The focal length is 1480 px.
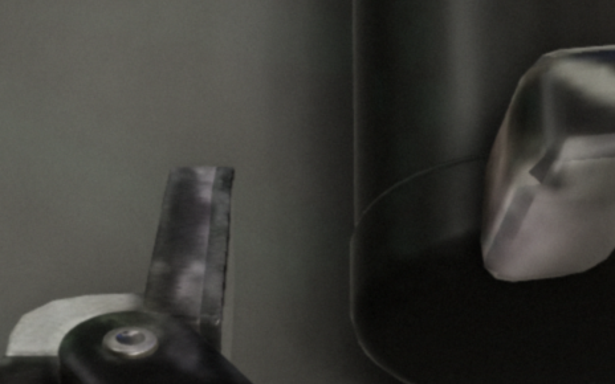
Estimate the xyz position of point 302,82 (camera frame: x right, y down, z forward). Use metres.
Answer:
(-0.001, -0.016, 0.224)

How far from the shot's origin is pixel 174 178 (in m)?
0.16

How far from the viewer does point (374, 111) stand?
184mm

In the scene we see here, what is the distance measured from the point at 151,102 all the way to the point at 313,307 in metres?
0.04

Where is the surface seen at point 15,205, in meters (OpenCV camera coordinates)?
(-0.042, 0.002, 0.213)

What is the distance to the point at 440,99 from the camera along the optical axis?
175 mm

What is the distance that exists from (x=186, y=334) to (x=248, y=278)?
0.280ft

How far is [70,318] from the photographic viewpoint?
13.3cm

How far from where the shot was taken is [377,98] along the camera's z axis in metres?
0.18

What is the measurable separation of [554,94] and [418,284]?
1.10 inches

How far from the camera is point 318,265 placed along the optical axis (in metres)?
0.21

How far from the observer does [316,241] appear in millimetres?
209

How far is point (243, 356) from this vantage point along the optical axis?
0.20 metres

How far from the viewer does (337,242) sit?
0.21 m

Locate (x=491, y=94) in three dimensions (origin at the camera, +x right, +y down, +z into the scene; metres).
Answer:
(0.021, -0.011, 0.173)
